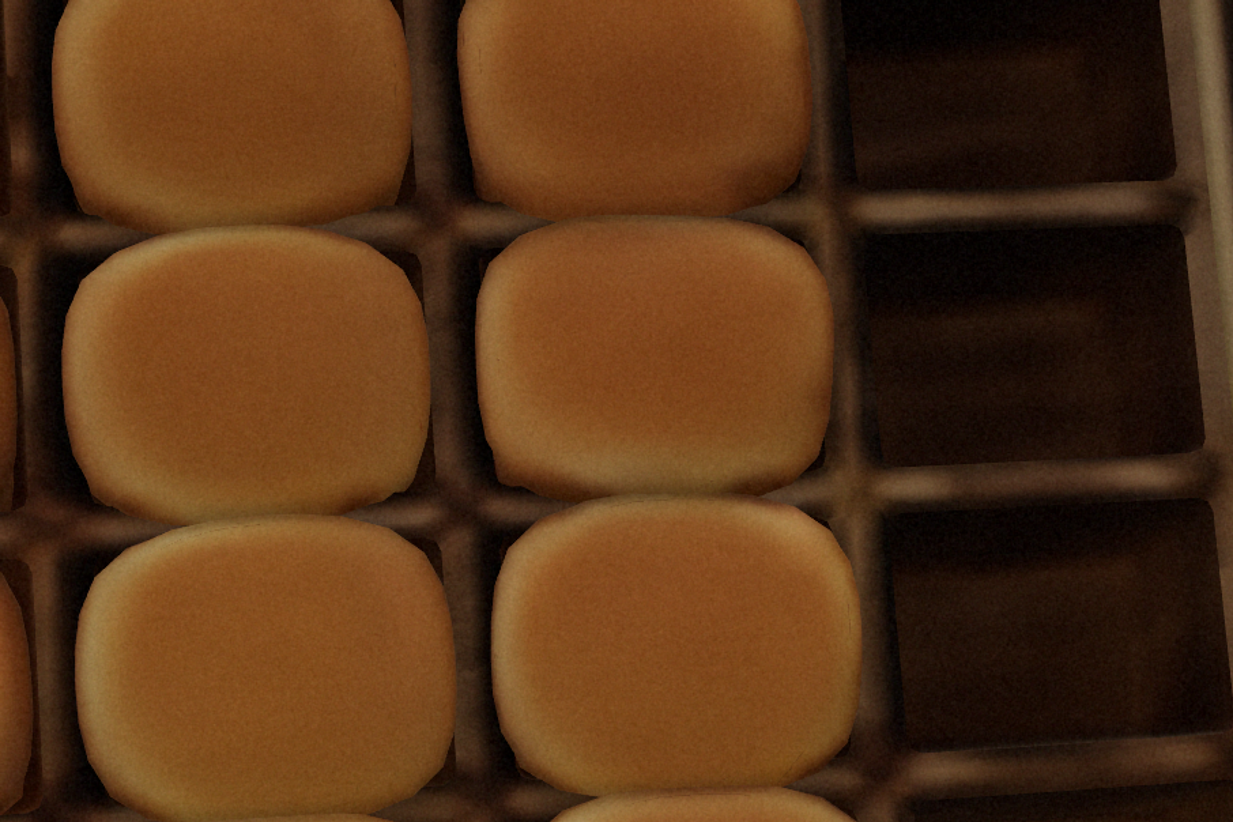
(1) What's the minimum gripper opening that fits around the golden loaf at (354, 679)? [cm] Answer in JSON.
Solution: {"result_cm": 5.9}
